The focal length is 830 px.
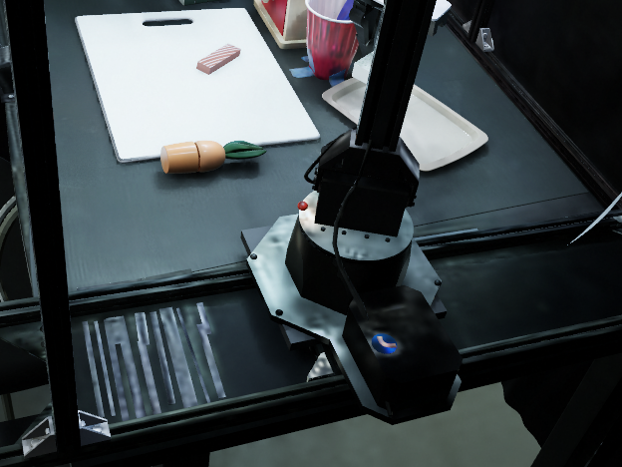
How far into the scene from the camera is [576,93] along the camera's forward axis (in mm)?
1183

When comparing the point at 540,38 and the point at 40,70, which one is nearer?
the point at 40,70

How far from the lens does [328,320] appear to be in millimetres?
865

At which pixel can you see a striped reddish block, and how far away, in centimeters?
[229, 53], 125.0 centimeters

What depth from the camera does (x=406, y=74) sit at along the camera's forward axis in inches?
29.01

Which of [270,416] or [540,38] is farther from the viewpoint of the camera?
[540,38]

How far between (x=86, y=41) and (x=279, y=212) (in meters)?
0.45

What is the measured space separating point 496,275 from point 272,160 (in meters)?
0.33

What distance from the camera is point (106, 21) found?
1.29 m

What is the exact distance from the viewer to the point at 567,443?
1.22 meters

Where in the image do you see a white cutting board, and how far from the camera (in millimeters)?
(142, 68), 1208 millimeters

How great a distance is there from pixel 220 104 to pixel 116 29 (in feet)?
0.79

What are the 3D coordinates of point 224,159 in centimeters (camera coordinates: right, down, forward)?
(-11.1, -9.5, 106.2)

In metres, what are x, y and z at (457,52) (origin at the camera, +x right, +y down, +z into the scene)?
(0.244, -0.303, 1.383)

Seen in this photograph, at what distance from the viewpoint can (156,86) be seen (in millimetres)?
1180

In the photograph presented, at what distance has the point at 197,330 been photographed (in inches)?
34.64

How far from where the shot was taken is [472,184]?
1128 mm

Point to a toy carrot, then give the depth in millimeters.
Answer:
[214,158], 1047 millimeters

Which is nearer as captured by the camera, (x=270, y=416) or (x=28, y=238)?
(x=270, y=416)

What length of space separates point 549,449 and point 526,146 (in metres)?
0.46
